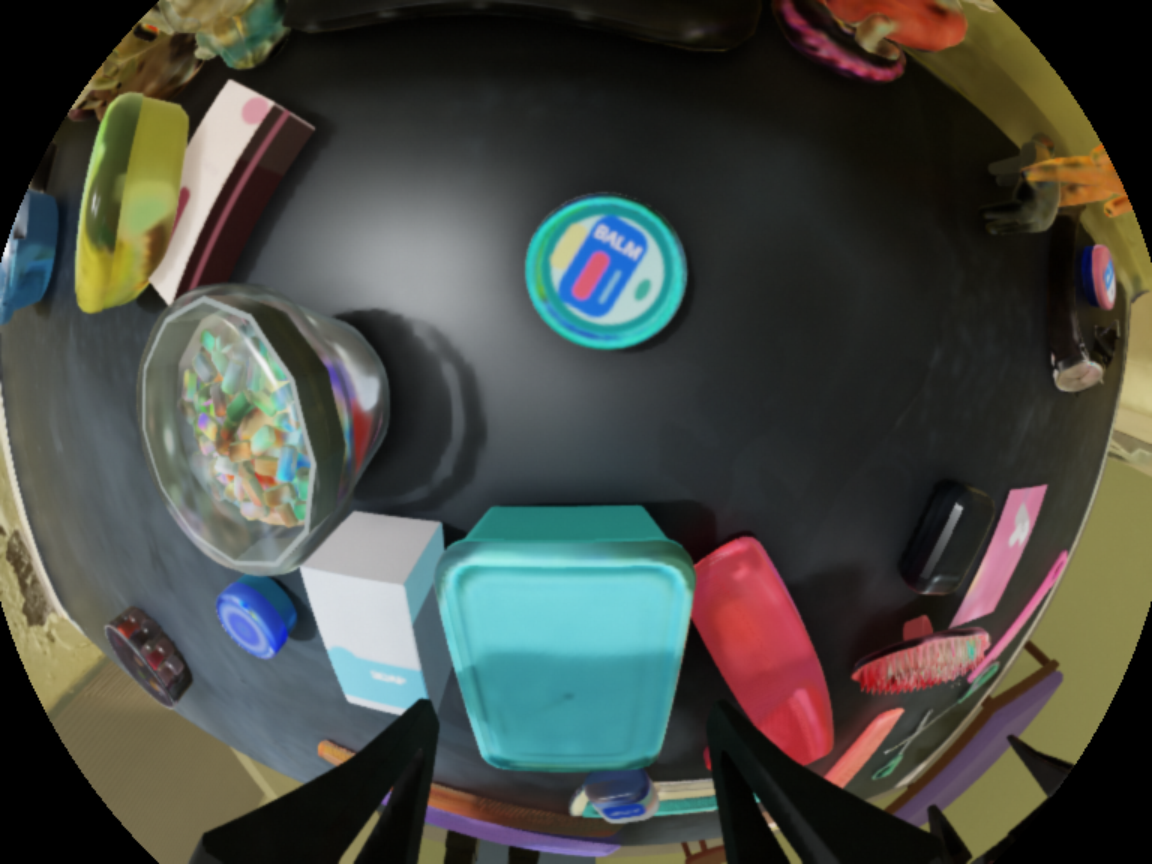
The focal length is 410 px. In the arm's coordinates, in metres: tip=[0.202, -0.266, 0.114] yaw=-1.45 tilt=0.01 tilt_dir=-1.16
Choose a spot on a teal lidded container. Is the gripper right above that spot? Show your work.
Teal lidded container: pixel (600, 635)
Going straight down, the gripper lands at: (572, 684)
Offset right in the image ≈ 0.008 m
Offset up in the image ≈ 0.021 m
Image right, in the arm's axes = (cos(yaw), sin(yaw)) = (cos(-1.45), sin(-1.45)) = (0.121, -0.993)
Image up, in the arm's axes = (-sin(yaw), cos(yaw)) = (0.993, 0.121)
Move = offset right · image right + offset up · image up = 0.008 · (0.121, -0.993) + 0.021 · (0.993, 0.121) = (0.022, -0.005) m
Goal = tip + move = (0.202, -0.266) + (0.022, -0.005) = (0.224, -0.271) m
Distance to move = √(0.022² + (-0.005)²) = 0.023 m
Lined up (within 0.02 m)? 0.023 ≥ 0.02, so no
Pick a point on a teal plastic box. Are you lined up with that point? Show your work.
Teal plastic box: pixel (548, 530)
Going straight down, the gripper lands at: (572, 684)
Offset right in the image ≈ -0.007 m
Offset up in the image ≈ 0.045 m
Image right, in the arm's axes = (cos(yaw), sin(yaw)) = (cos(-1.45), sin(-1.45)) = (0.121, -0.993)
Image up, in the arm's axes = (-sin(yaw), cos(yaw)) = (0.993, 0.121)
Move = offset right · image right + offset up · image up = -0.007 · (0.121, -0.993) + 0.045 · (0.993, 0.121) = (0.044, 0.012) m
Goal = tip + move = (0.202, -0.266) + (0.044, 0.012) = (0.246, -0.254) m
Distance to move = √(0.044² + 0.012²) = 0.046 m
Lined up (within 0.02 m)? 0.046 ≥ 0.02, so no
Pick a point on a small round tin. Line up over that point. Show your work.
Small round tin: pixel (615, 260)
Going straight down, the gripper lands at: (572, 684)
Offset right in the image ≈ 0.012 m
Offset up in the image ≈ 0.119 m
Image right, in the arm's axes = (cos(yaw), sin(yaw)) = (cos(-1.45), sin(-1.45)) = (0.121, -0.993)
Image up, in the arm's axes = (-sin(yaw), cos(yaw)) = (0.993, 0.121)
Move = offset right · image right + offset up · image up = 0.012 · (0.121, -0.993) + 0.119 · (0.993, 0.121) = (0.120, 0.002) m
Goal = tip + move = (0.202, -0.266) + (0.120, 0.002) = (0.322, -0.264) m
Distance to move = √(0.120² + 0.002²) = 0.120 m
Lined up to begin with (within 0.02 m)? 0.120 ≥ 0.02, so no
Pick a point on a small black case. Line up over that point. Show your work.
Small black case: pixel (948, 551)
Going straight down, the gripper lands at: (572, 684)
Offset right in the image ≈ 0.166 m
Offset up in the image ≈ 0.018 m
Image right, in the arm's axes = (cos(yaw), sin(yaw)) = (cos(-1.45), sin(-1.45)) = (0.121, -0.993)
Image up, in the arm's axes = (-sin(yaw), cos(yaw)) = (0.993, 0.121)
Move = offset right · image right + offset up · image up = 0.166 · (0.121, -0.993) + 0.018 · (0.993, 0.121) = (0.038, -0.163) m
Goal = tip + move = (0.202, -0.266) + (0.038, -0.163) = (0.240, -0.429) m
Distance to move = √(0.038² + (-0.163)²) = 0.167 m
Lined up to begin with (within 0.02 m)? 0.167 ≥ 0.02, so no
